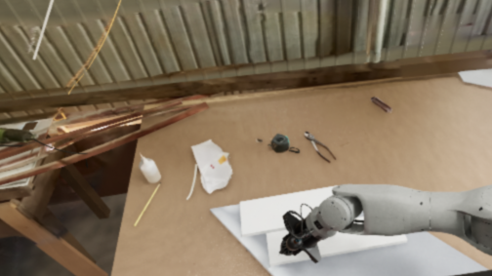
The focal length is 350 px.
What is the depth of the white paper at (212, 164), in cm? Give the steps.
Real size ≈ 11.6 cm
Endpoints: (199, 169), (229, 160)
Size in the image = √((229 - 199)² + (169 - 160)²) = 31 px
Depth = focal length × real size / size in the image = 350 × 11.6 / 31 = 131.0 cm
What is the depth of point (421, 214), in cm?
68.4
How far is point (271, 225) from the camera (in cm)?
108.2
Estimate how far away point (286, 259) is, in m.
1.001
